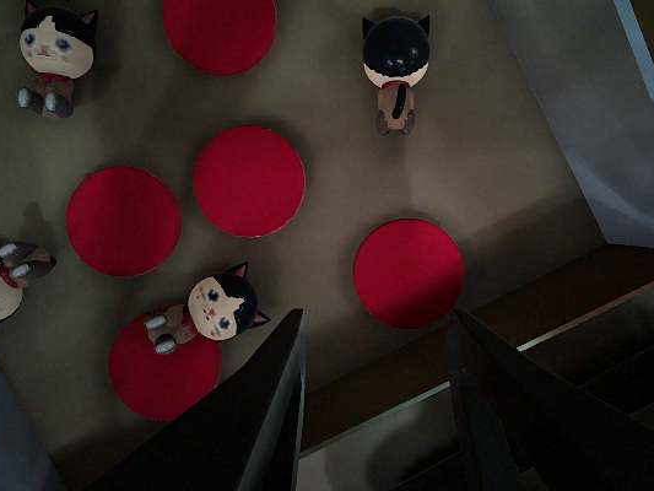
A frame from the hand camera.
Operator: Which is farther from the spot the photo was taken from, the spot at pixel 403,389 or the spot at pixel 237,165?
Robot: The farther one is the spot at pixel 237,165.
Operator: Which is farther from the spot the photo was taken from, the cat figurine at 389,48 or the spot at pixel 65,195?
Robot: The farther one is the spot at pixel 65,195.
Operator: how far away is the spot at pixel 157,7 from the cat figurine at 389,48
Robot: Looks like 9.9 centimeters.
